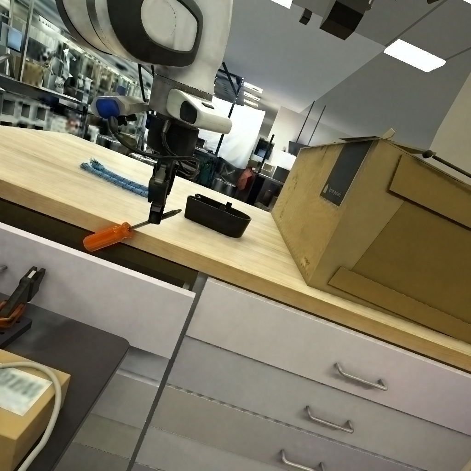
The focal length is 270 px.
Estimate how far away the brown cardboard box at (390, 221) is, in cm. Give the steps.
True size ≈ 35.8 cm
Opposite edges: (361, 304), (417, 147)
Size in pixels = √((417 - 361)² + (304 - 147)²) = 167 px
Depth = focal length · true size / size in pixels = 270 · 35.8 / 167 = 57.9 cm
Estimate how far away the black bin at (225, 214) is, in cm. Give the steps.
True size ≈ 17.0 cm
Opposite edges: (186, 201), (246, 227)
Size in pixels = √((246 - 186)² + (227 - 201)²) = 65 px
Depth = focal length · true size / size in pixels = 270 · 17.0 / 65 = 70.6 cm
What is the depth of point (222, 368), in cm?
61.3
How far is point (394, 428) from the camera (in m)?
0.645
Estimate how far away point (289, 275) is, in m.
0.619
